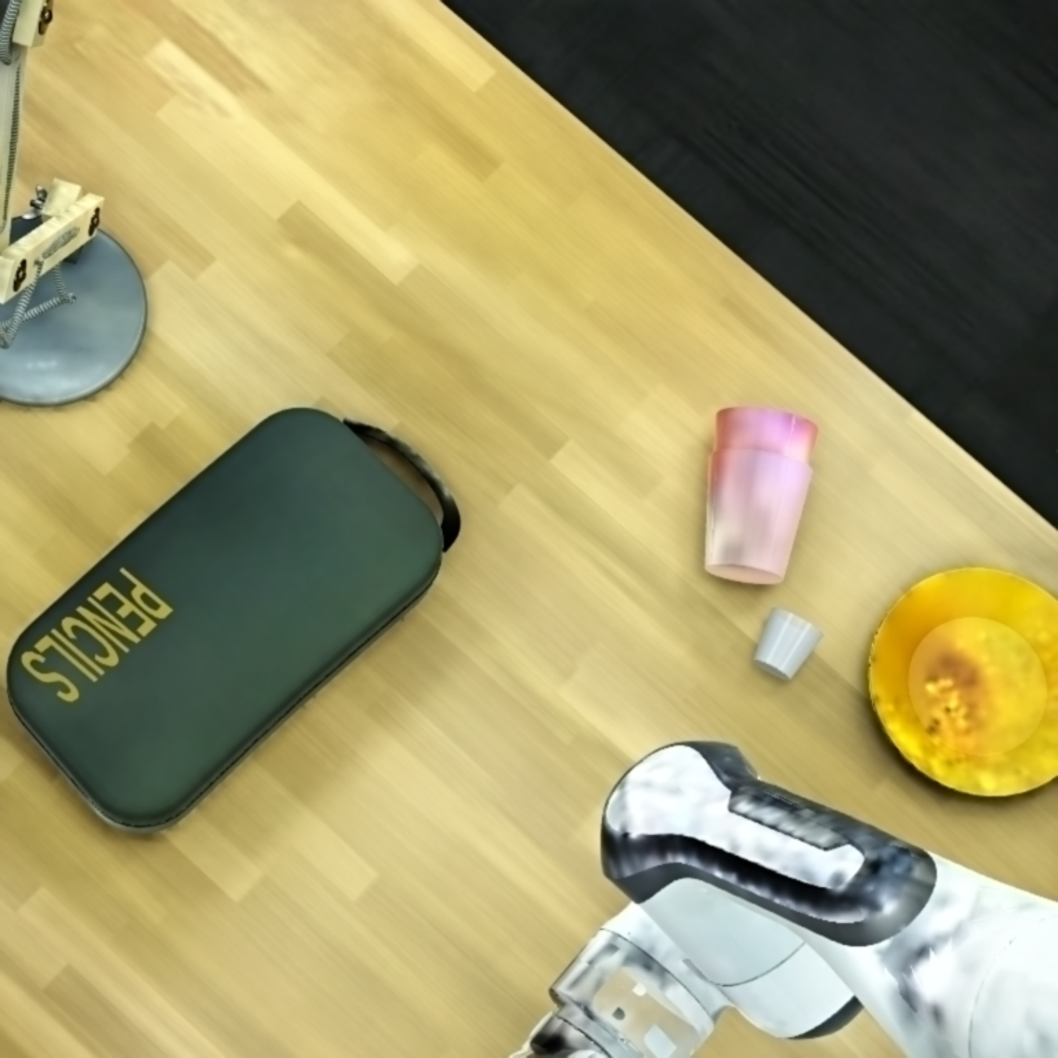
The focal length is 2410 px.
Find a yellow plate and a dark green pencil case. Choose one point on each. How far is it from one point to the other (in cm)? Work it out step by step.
Yellow plate: pixel (940, 688), depth ≈ 175.6 cm
Dark green pencil case: pixel (347, 539), depth ≈ 166.2 cm
Offset in the image plane ≈ 43.8 cm
Depth offset = 175.6 − 166.2 = 9.4 cm
Straight-line distance = √(offset in the image plane² + depth offset²) = √(43.8² + 9.4²) = 44.8 cm
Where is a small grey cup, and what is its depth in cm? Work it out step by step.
Pixel: (772, 656)
Opposite edges: (771, 673), (799, 617)
Apparent span = √((799 − 771)² + (673 − 617)²) = 63 px
Physical span ≈ 4.7 cm
Depth = focal length × physical span ÷ apparent span = 2410 × 4.7 ÷ 63 = 179.8 cm
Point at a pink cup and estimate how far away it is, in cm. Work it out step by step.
Pixel: (732, 420)
Opposite edges: (715, 426), (815, 439)
Apparent span = √((815 − 715)² + (439 − 426)²) = 101 px
Physical span ≈ 7.3 cm
Depth = focal length × physical span ÷ apparent span = 2410 × 7.3 ÷ 101 = 174.2 cm
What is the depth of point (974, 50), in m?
2.754
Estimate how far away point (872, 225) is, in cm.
267.3
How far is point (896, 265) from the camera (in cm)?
266.2
